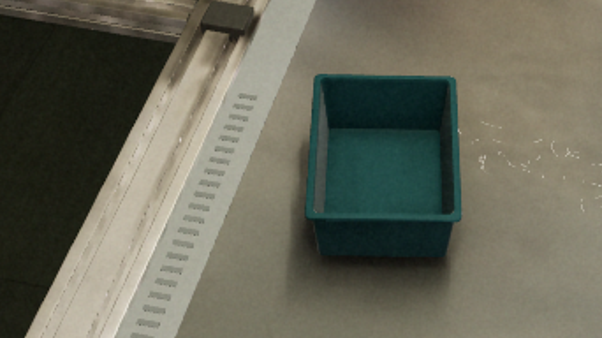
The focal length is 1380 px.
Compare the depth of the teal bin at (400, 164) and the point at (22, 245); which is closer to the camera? teal bin at (400, 164)
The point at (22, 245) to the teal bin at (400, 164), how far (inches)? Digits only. 43.1
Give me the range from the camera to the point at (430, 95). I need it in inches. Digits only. 42.1
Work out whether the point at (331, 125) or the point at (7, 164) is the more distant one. point at (7, 164)
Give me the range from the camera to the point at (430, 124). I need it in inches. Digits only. 42.9
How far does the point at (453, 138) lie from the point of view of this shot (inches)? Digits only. 40.0
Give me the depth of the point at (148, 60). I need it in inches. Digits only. 91.4
